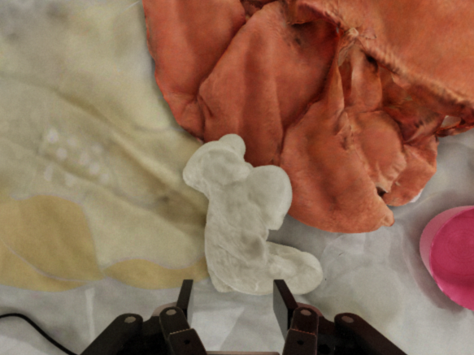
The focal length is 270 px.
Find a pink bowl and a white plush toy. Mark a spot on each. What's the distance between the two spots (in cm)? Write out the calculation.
Pink bowl: pixel (471, 259), depth ≈ 33.3 cm
White plush toy: pixel (252, 261), depth ≈ 25.7 cm
Difference in the image plane ≈ 27.7 cm
Depth difference = 33.3 - 25.7 = 7.6 cm
Straight-line distance = √(difference in the image plane² + depth difference²) = √(27.7² + 7.6²) = 28.7 cm
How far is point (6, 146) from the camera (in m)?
0.361
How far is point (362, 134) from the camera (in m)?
0.283
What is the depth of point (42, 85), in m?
0.362
